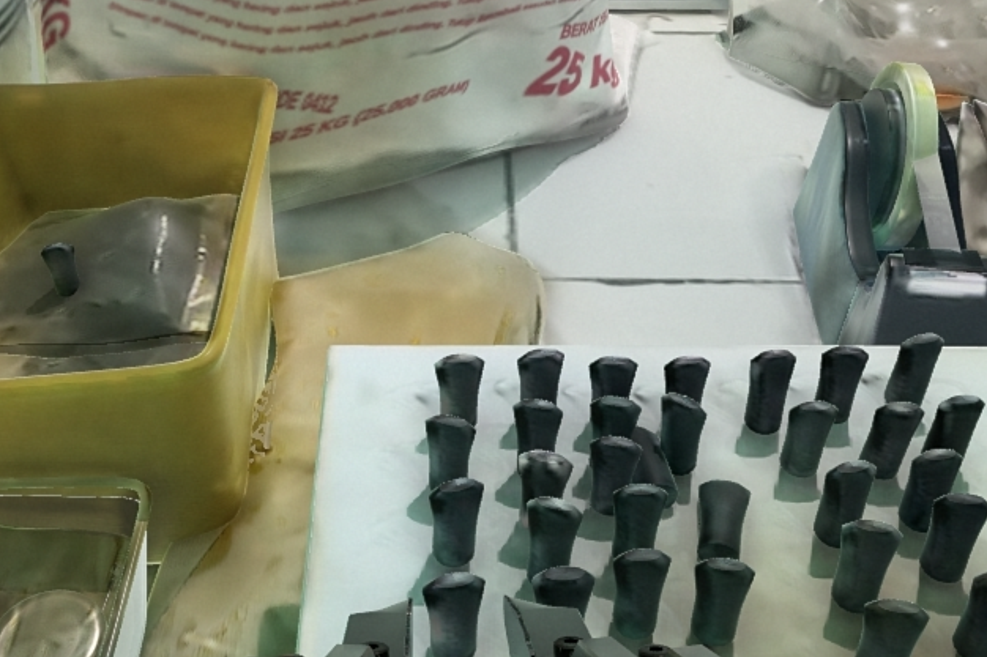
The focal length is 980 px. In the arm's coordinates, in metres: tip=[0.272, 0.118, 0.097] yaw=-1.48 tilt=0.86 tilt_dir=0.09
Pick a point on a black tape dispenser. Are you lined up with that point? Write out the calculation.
Black tape dispenser: at (902, 166)
Going straight down, the gripper lands at: (457, 648)
Offset right in the image ≈ 0.228 m
Offset up in the image ≈ 0.268 m
Image right, in the arm's axes = (cos(yaw), sin(yaw)) = (cos(-1.48), sin(-1.48)) = (0.091, -0.996)
Image up, in the arm's axes = (-sin(yaw), cos(yaw)) = (0.996, 0.091)
Move = offset right × image right + offset up × image up = 0.228 × (0.091, -0.996) + 0.268 × (0.996, 0.091) = (0.288, -0.203) m
New position = tip + move = (0.272, 0.118) + (0.288, -0.203) = (0.560, -0.085) m
Length of the move = √(0.288² + (-0.203)²) = 0.352 m
Lined up (within 0.02 m)? 0.352 ≥ 0.02, so no
